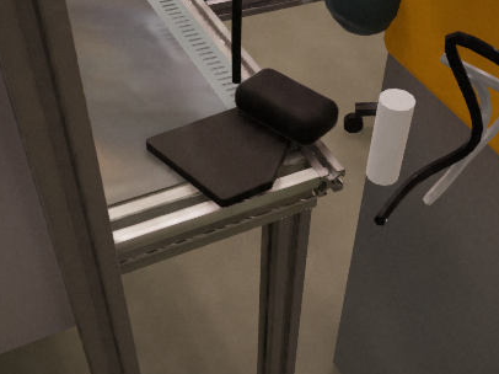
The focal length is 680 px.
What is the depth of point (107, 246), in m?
0.504
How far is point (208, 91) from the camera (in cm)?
75.6
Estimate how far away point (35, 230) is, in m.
0.518
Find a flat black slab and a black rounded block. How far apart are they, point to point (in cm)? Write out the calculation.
Flat black slab: pixel (227, 170), depth ≈ 65.3 cm
Black rounded block: pixel (296, 106), depth ≈ 67.4 cm
Difference in the image plane ≈ 9.2 cm
Depth difference = 67.4 − 65.3 = 2.1 cm
Total distance = √(difference in the image plane² + depth difference²) = √(9.2² + 2.1²) = 9.4 cm
